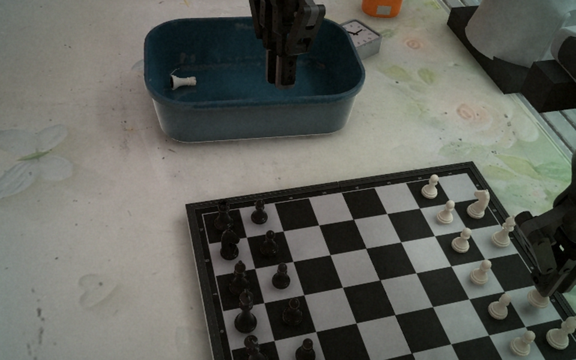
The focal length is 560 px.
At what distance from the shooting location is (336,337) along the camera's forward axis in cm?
45.6

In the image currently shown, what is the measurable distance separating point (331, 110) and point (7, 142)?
0.35 metres

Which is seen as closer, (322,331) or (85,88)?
(322,331)

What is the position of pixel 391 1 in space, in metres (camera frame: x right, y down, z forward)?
(0.150, -0.260, 0.812)

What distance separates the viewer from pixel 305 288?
0.48 m

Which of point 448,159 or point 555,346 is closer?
point 555,346

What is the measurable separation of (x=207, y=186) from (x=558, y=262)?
0.33 m

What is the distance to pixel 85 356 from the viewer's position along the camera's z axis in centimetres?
44.7

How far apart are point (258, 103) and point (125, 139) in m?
0.16

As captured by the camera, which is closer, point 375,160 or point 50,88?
point 375,160

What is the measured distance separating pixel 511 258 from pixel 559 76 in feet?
0.69

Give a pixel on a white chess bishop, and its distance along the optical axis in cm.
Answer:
[553, 340], 46.1 cm

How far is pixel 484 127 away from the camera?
678 mm

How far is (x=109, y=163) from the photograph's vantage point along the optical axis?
0.59m

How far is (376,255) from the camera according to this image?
51.5 cm

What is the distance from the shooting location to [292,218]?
21.16 inches

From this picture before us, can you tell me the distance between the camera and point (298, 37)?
55.3 cm

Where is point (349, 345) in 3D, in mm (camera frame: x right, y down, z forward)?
(50, 134, 452)
